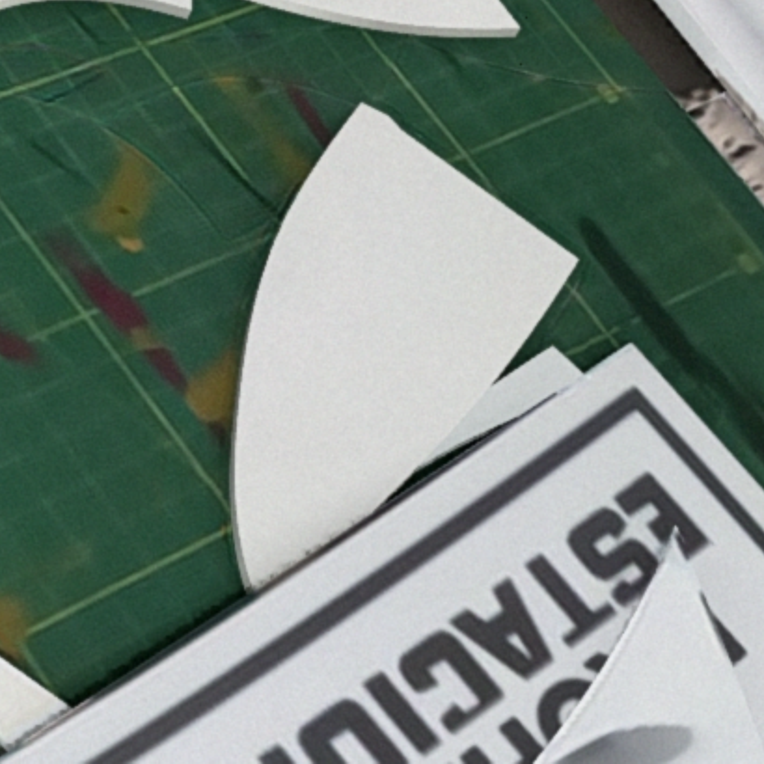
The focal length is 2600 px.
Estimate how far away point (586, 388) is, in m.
0.523
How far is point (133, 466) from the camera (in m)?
0.473
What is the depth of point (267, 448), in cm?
48.2
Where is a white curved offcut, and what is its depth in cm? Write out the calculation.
Pixel: (407, 263)
Edges: (251, 305), (437, 445)
Size in pixels = sqrt((437 - 251)^2 + (445 - 305)^2) = 233 px
Real size ≈ 4.5 cm
Distance = focal length * real size / size in pixels = 2600 * 4.5 / 233 = 50.2 cm
